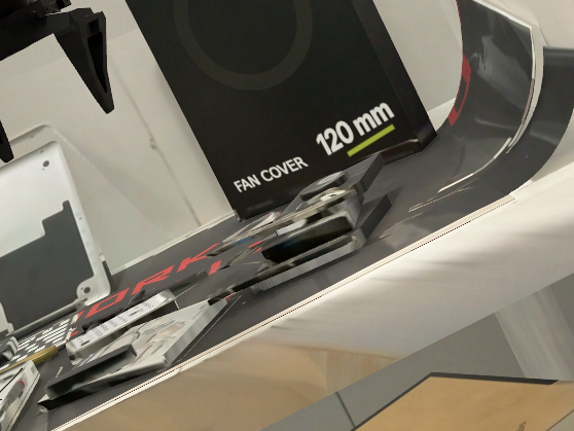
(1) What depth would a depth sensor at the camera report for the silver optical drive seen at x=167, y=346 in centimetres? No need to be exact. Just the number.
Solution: 115
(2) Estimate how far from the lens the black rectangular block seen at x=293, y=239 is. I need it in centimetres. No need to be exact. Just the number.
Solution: 123
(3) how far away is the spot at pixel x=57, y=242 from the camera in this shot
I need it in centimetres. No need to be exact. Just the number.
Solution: 162
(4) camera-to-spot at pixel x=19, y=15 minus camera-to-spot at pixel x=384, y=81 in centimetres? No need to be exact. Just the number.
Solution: -35
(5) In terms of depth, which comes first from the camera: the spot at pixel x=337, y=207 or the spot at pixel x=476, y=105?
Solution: spot at pixel x=337, y=207
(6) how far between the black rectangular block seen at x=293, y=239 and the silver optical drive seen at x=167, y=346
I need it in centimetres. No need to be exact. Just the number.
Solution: 15
